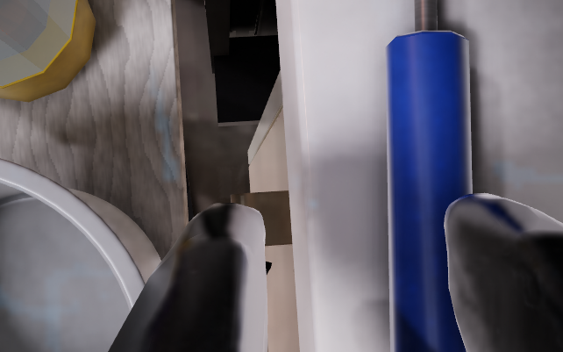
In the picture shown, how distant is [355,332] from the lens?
137 millimetres

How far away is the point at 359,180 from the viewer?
0.455 ft

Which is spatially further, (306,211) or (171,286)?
(306,211)

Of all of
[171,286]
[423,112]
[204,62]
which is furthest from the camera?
[204,62]

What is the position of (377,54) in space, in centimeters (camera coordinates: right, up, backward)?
(2.0, 2.5, -14.0)

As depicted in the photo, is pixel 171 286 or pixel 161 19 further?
pixel 161 19

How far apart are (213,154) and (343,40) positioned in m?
0.836

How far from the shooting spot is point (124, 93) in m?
0.219

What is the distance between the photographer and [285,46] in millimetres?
159

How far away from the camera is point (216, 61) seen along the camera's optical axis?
86.0 cm

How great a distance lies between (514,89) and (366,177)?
3.7 centimetres

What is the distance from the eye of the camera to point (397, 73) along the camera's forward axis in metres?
0.128

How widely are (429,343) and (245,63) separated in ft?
2.507

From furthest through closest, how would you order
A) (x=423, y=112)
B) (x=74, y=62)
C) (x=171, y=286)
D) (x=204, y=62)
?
(x=204, y=62) > (x=74, y=62) > (x=423, y=112) > (x=171, y=286)

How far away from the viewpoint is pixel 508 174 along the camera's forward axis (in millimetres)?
141

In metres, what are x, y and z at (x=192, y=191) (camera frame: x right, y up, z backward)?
(-0.129, -0.023, -0.963)

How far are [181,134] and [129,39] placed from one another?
3.6 cm

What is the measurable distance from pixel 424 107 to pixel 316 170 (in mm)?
26

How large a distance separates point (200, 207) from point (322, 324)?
83.6 centimetres

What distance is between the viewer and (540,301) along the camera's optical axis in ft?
0.230

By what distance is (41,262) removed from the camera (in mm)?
211

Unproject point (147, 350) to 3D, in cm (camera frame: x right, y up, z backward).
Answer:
(-1.2, -1.6, -6.2)

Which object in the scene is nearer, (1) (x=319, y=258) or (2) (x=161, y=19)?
(1) (x=319, y=258)
